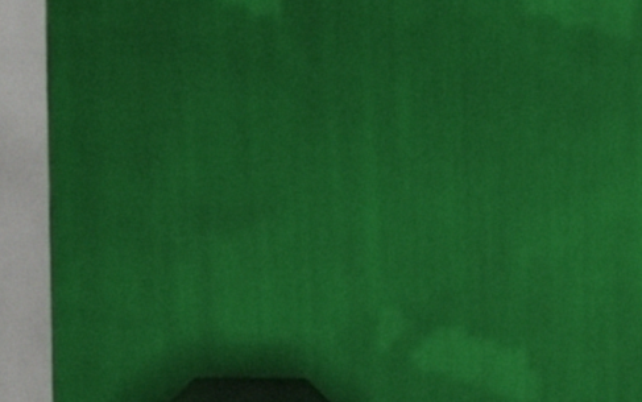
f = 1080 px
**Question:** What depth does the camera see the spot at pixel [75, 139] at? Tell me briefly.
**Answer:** 110 millimeters from the camera.

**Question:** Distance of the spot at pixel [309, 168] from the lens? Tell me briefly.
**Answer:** About 111 millimeters from the camera.

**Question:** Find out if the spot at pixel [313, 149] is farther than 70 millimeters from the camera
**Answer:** Yes

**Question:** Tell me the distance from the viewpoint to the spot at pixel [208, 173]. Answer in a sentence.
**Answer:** It's roughly 111 millimeters from the lens.

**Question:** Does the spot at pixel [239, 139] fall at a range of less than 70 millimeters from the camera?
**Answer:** No

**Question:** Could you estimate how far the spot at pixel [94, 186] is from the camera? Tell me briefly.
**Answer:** Approximately 111 millimeters.

